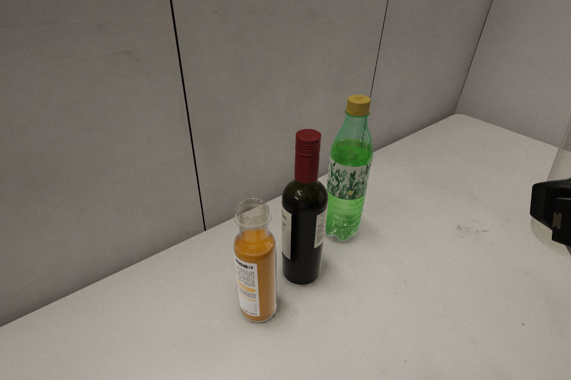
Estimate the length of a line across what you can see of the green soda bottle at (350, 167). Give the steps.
Physical size ≈ 6.0 cm
Endpoints: (329, 163), (369, 171)
Size in pixels = sqrt((369 - 329)^2 + (171 - 163)^2) = 41 px
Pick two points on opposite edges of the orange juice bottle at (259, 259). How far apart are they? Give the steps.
Physical size ≈ 4.9 cm
Endpoints: (235, 259), (276, 259)
Size in pixels = 276 - 235 = 41 px
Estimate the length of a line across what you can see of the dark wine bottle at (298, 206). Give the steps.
Physical size ≈ 6.0 cm
Endpoints: (281, 206), (327, 206)
Size in pixels = 327 - 281 = 46 px
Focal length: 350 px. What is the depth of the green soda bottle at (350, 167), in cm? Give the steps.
Distance from the camera = focal length * physical size / size in pixels = 350 * 6.0 / 41 = 51.2 cm
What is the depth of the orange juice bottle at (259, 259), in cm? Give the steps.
Distance from the camera = focal length * physical size / size in pixels = 350 * 4.9 / 41 = 41.8 cm
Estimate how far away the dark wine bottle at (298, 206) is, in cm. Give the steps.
Distance from the camera = focal length * physical size / size in pixels = 350 * 6.0 / 46 = 45.7 cm
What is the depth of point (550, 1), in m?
0.749
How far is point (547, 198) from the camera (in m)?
0.210
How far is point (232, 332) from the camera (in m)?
0.469
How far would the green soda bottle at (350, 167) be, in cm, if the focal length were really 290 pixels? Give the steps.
Distance from the camera = focal length * physical size / size in pixels = 290 * 6.0 / 41 = 42.4 cm
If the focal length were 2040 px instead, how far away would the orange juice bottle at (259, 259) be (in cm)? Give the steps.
Distance from the camera = focal length * physical size / size in pixels = 2040 * 4.9 / 41 = 243.8 cm
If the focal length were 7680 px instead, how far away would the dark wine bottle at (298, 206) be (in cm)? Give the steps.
Distance from the camera = focal length * physical size / size in pixels = 7680 * 6.0 / 46 = 1001.7 cm
